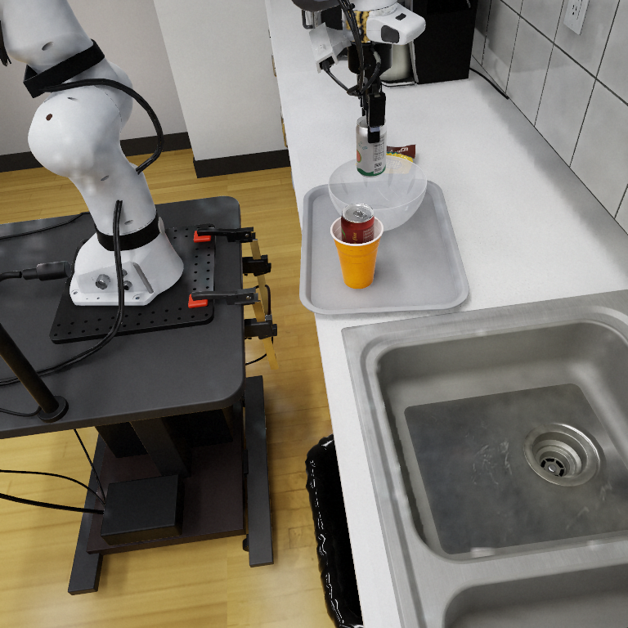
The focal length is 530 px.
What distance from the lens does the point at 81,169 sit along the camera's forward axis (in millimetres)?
781

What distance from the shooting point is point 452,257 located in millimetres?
1012

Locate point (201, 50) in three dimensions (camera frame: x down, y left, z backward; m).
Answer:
(-1.227, 0.523, -2.476)

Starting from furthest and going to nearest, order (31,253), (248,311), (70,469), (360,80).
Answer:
1. (248,311)
2. (70,469)
3. (31,253)
4. (360,80)

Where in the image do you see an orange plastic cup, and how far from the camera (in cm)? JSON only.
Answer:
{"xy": [361, 256], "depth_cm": 91.6}

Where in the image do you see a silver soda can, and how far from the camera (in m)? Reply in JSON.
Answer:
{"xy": [370, 168], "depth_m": 1.017}

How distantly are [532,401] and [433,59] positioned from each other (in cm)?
106.4

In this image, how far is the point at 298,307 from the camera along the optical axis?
2.167m

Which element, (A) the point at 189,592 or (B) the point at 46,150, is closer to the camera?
(B) the point at 46,150

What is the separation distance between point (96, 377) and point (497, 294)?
0.720 meters

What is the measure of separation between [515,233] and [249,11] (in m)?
1.906

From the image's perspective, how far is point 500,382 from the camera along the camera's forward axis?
0.959 meters

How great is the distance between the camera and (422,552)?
65.9 cm

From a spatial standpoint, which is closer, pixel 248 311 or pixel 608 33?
pixel 608 33

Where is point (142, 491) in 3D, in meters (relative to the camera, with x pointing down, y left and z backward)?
(0.488, 0.470, -1.461)

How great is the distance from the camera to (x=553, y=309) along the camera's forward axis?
0.913m

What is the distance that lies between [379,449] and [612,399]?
1.454ft

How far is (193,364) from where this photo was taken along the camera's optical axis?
0.927m

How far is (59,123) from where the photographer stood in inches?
29.05
